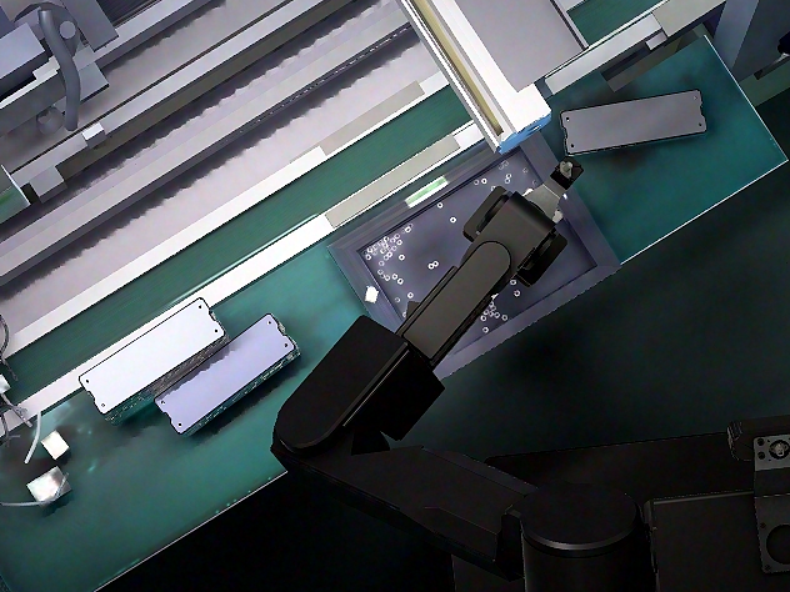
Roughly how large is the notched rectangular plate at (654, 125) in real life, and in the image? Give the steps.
Actual span ≈ 16.0 cm
Opposite edges: (566, 133), (702, 110)
Apparent span = √((702 − 566)² + (133 − 110)²) = 138 px
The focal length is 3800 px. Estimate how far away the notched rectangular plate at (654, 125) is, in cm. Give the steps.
Depth = focal length × actual span ÷ apparent span = 3800 × 16.0 ÷ 138 = 440.6 cm
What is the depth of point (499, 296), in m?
4.375
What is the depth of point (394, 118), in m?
4.387
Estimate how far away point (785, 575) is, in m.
3.786
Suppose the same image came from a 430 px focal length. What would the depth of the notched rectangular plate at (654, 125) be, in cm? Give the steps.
Depth = focal length × actual span ÷ apparent span = 430 × 16.0 ÷ 138 = 49.9 cm
